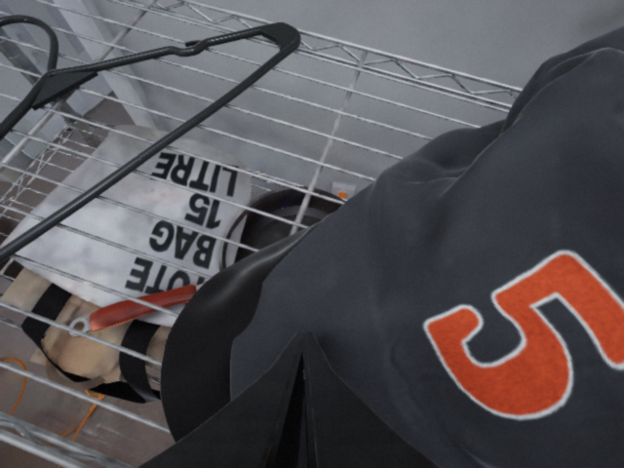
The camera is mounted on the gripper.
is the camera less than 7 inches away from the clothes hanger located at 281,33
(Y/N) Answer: N
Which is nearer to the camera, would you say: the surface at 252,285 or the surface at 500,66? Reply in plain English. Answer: The surface at 252,285 is the nearer one.
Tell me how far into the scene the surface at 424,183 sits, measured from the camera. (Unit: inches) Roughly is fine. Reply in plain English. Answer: Close to 4 inches.
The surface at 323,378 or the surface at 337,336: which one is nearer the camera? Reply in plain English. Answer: The closer one is the surface at 323,378.
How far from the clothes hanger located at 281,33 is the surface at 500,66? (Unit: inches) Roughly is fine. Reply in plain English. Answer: About 19 inches apart.
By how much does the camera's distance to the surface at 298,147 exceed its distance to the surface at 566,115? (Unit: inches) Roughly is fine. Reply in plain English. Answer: About 32 inches further away.
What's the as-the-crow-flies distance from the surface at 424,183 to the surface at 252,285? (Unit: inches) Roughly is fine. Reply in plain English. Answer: Estimated: 4 inches.
